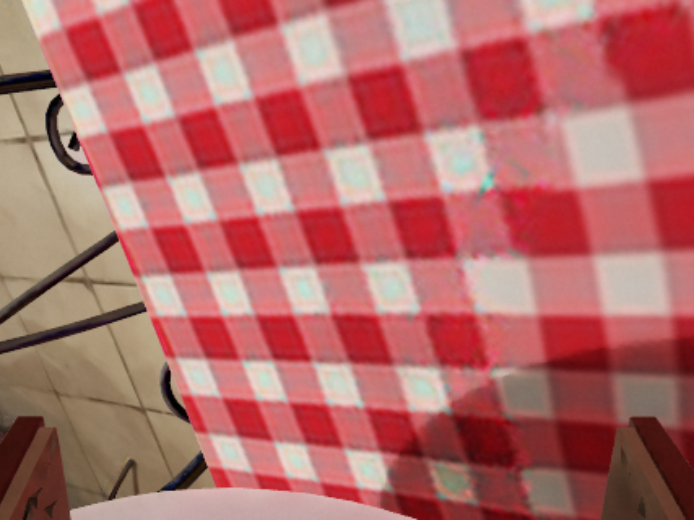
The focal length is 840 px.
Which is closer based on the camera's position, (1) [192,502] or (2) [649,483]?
(2) [649,483]

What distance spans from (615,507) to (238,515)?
6.1 centimetres

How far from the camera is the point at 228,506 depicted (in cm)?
14.6

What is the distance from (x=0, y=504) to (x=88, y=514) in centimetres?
5.6

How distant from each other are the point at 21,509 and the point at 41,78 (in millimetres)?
477

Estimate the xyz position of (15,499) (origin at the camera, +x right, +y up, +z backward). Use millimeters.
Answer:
(-40, -29, -100)

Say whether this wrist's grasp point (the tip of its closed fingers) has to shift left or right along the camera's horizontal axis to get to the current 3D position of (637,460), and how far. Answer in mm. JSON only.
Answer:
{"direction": "right", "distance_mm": 39}

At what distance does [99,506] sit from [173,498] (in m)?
0.015

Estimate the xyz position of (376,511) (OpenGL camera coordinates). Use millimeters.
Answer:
(5, -47, -158)

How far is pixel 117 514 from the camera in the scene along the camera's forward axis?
14.7cm

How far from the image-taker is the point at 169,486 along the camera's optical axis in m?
0.561

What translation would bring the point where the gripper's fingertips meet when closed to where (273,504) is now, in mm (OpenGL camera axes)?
(-11, -11, -29)

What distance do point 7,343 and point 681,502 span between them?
0.474 m

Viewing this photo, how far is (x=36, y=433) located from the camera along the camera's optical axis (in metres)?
0.111

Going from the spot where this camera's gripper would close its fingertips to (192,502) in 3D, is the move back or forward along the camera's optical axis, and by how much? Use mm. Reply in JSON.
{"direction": "forward", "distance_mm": 30}

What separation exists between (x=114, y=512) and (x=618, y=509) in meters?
0.086

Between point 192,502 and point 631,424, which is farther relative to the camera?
point 192,502

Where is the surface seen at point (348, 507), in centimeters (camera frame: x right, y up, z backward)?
(0.0, -4.5, -15.4)

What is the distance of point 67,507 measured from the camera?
0.119 metres

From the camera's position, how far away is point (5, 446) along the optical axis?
10.8 centimetres

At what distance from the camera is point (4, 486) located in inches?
3.96

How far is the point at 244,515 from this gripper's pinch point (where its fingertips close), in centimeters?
2.8

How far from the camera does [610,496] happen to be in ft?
0.383

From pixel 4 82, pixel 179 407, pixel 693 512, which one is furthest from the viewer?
pixel 179 407

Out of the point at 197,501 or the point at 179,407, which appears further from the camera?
the point at 179,407

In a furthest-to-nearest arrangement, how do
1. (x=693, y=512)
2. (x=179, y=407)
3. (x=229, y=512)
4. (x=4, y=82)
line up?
(x=179, y=407), (x=4, y=82), (x=229, y=512), (x=693, y=512)

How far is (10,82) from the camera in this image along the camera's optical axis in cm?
51.7
